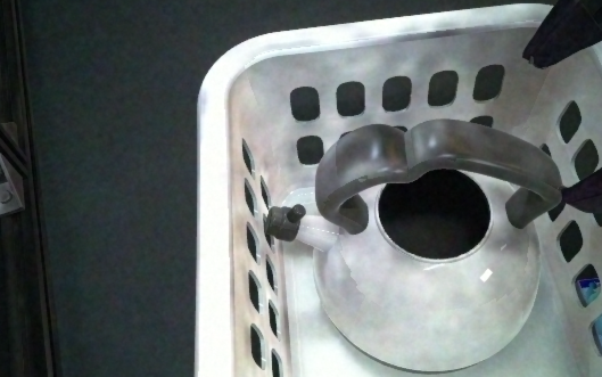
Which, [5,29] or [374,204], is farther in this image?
[5,29]

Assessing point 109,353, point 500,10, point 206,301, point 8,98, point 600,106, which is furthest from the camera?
point 8,98

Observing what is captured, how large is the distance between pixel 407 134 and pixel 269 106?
0.319ft

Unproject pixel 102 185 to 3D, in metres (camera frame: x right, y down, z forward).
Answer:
(-0.133, -0.002, 0.386)

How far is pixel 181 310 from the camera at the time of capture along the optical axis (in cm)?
33.1

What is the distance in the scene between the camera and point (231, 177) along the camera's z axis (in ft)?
0.817

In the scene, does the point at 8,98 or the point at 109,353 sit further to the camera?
the point at 8,98

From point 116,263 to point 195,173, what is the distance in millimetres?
78

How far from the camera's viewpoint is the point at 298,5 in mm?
471

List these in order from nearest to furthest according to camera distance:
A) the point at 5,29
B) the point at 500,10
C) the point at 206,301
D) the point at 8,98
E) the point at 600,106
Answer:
the point at 206,301
the point at 600,106
the point at 500,10
the point at 8,98
the point at 5,29

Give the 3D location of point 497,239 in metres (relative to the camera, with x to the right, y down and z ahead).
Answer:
(0.091, 0.024, 0.263)

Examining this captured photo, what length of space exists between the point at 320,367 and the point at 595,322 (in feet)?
0.459

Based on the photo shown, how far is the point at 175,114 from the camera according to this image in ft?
1.364

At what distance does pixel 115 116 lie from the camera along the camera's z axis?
0.419 metres

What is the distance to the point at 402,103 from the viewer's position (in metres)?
0.404

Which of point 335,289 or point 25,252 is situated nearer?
point 335,289

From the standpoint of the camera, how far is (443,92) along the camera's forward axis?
40.7 centimetres

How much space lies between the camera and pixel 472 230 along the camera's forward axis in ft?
1.062

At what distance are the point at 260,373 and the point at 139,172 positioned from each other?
0.200 meters

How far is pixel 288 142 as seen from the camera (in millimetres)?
332

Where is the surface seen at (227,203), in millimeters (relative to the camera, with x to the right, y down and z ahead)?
(-31, 6, 238)

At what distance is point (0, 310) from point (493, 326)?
10.90 inches

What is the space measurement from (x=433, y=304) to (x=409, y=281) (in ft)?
0.048
